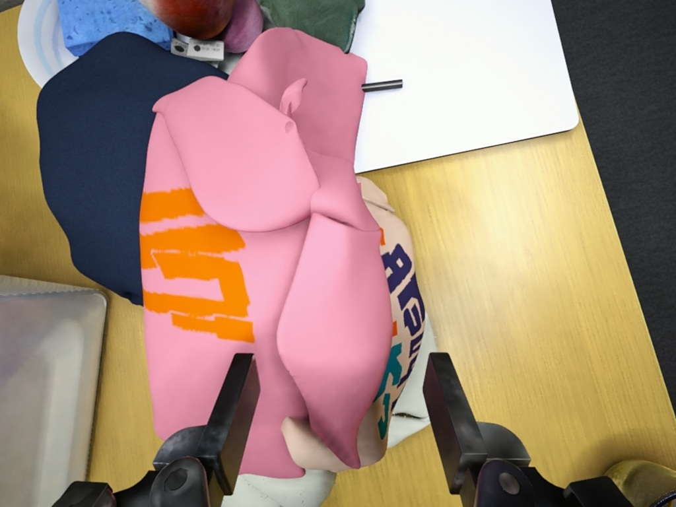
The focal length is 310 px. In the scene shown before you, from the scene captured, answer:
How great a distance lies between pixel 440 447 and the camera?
10.2 cm

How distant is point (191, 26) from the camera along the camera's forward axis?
0.815ft

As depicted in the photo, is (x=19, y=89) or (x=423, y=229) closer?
(x=423, y=229)

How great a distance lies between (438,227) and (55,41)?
41.1 cm

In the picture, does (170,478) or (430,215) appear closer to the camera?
(170,478)

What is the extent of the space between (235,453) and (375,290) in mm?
82

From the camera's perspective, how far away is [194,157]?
0.136 metres

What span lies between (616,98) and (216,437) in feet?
4.362

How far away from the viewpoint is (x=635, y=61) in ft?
3.084

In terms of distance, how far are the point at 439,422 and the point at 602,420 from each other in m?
0.236

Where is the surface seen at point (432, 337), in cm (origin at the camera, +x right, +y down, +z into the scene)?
(7.7, 6.8, 25.4)

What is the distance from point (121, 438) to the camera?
299mm

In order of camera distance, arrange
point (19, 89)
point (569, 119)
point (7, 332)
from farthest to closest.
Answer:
point (19, 89)
point (569, 119)
point (7, 332)

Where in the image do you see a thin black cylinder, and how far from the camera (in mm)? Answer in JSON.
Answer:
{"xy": [382, 85], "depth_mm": 274}

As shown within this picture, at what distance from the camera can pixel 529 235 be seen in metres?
0.260

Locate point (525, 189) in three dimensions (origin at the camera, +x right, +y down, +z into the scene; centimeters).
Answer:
(15.9, -5.4, 26.3)

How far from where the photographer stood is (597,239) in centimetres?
25.3

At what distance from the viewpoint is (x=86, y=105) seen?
226 mm
